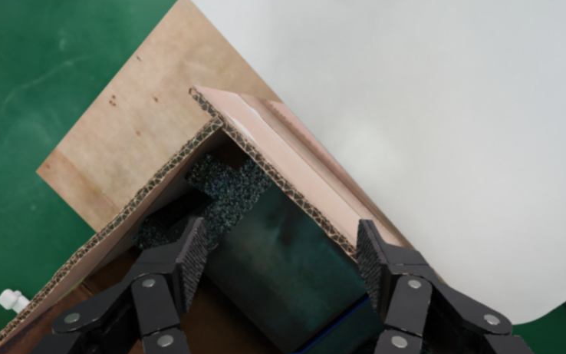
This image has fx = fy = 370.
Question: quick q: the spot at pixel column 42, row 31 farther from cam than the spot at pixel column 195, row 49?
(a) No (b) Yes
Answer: b

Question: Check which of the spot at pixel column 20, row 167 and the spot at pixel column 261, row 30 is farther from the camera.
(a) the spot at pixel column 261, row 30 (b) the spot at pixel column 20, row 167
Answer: b

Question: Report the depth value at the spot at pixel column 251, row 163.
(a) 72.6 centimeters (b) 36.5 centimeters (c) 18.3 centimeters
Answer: b

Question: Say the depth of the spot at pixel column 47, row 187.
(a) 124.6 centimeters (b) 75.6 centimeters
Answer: a

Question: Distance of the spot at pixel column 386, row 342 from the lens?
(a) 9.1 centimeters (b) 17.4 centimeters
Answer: a

